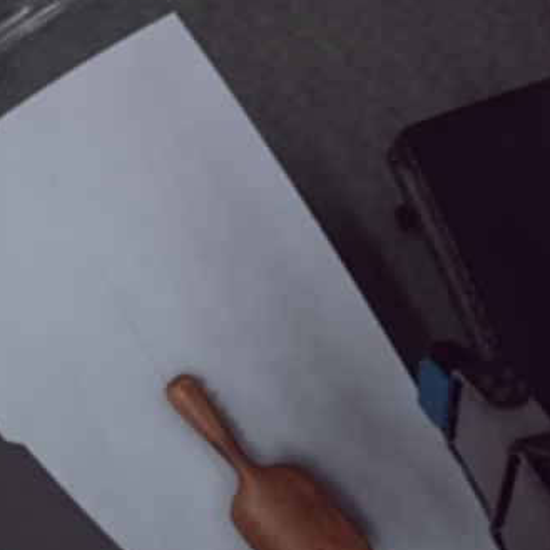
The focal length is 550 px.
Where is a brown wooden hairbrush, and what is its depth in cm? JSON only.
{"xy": [306, 529], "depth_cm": 45.1}
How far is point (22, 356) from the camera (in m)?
0.502
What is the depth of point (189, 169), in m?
0.504
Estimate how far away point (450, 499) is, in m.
0.497
